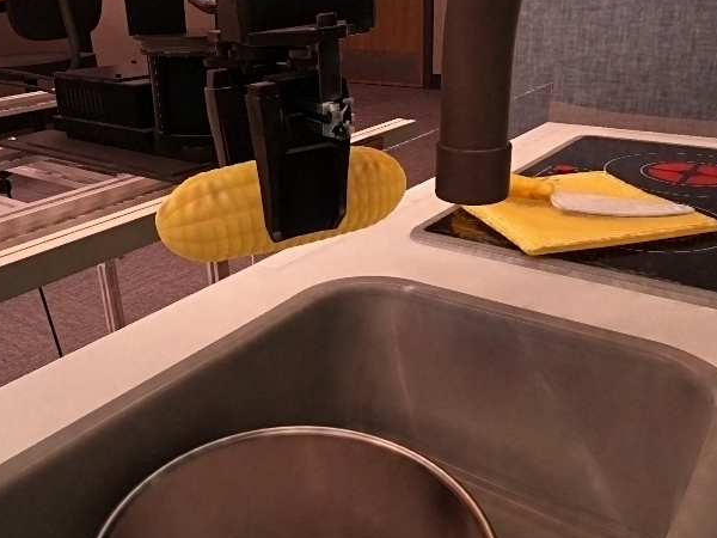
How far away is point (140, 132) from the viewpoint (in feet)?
1.787

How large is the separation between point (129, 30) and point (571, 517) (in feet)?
1.424

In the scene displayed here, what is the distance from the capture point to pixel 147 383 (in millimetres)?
251

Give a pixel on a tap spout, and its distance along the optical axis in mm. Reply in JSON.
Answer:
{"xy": [469, 130], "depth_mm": 208}

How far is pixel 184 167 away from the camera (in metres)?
0.513

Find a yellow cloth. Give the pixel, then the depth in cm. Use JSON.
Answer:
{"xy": [539, 220], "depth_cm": 38.6}

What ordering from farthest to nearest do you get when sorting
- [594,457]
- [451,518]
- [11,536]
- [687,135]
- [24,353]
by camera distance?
[24,353] → [687,135] → [594,457] → [451,518] → [11,536]

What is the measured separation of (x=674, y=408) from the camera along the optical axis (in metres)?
0.259

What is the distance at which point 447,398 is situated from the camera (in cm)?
31.2

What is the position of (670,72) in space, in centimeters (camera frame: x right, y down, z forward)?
(28.8, -18.2, 66.1)

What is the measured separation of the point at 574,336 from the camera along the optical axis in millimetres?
280

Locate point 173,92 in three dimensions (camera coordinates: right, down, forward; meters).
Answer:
(-0.137, -0.130, 0.517)

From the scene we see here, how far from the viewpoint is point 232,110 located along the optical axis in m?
0.247

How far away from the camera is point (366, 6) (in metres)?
0.225

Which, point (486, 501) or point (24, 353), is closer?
point (486, 501)

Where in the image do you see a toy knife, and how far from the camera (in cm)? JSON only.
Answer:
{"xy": [531, 193], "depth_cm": 41.0}

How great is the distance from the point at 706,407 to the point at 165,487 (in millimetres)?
182

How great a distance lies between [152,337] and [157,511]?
0.083 meters

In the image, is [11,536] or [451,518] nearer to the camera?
[11,536]

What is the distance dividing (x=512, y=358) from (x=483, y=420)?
30 millimetres
